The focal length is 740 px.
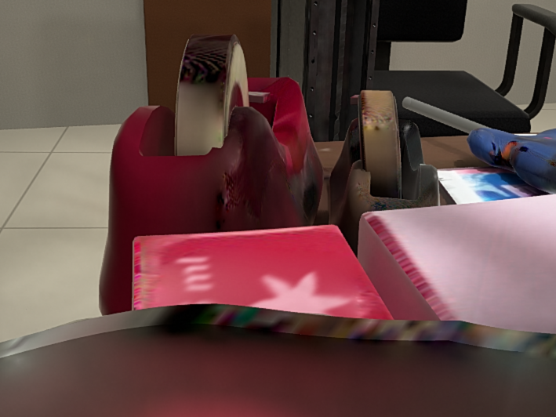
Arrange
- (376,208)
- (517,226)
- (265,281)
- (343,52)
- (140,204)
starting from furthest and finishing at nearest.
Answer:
(343,52) > (376,208) > (140,204) > (517,226) > (265,281)

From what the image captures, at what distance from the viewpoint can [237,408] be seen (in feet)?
0.499

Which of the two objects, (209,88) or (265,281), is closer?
(265,281)

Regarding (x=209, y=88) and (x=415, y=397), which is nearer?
(x=415, y=397)

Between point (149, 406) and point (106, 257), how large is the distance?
223mm

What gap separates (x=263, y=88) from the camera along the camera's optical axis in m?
0.516

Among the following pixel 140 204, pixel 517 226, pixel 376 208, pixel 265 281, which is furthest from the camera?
pixel 376 208

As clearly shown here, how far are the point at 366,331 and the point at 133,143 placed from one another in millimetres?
227

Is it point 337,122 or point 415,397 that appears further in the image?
point 337,122

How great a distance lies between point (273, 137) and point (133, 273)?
0.198 metres

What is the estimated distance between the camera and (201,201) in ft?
1.116

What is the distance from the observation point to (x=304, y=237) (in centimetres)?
24.3

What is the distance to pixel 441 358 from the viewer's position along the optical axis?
0.144 metres

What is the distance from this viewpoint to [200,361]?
0.148 metres

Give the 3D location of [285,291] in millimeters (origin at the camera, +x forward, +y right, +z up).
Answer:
(212, 2, -24)

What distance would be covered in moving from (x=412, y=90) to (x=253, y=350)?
169.2cm

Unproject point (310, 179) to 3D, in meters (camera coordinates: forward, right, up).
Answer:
(0.501, 0.022, 0.019)

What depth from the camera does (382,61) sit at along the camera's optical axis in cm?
209.4

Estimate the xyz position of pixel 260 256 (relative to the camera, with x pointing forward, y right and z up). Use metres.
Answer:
(0.231, -0.005, -0.015)

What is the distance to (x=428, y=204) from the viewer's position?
37.3cm

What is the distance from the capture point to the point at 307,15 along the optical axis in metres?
1.030

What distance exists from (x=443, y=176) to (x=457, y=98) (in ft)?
4.103

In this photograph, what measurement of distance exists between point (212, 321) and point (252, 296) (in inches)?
2.58
